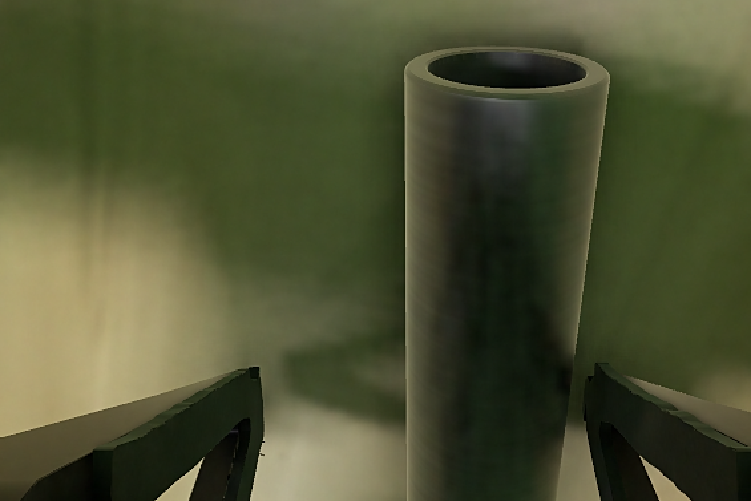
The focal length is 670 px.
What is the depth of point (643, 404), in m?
0.107
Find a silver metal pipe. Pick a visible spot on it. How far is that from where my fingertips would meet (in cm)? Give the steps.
Where the fingertips would meet: pixel (424, 392), depth ≈ 14.5 cm
Silver metal pipe: pixel (464, 328), depth ≈ 10.9 cm
Ahead = object depth - fingertip depth = 10.9 - 14.5 = -3.6 cm
Right of the fingertips ≈ 0.7 cm
Down from the fingertips ≈ -2.0 cm
Total distance = √(ahead² + right² + down²) = √((-3.6)² + 0.7² + (-2.0)²) = 4.2 cm
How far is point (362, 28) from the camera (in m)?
0.120
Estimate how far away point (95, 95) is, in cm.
12.6
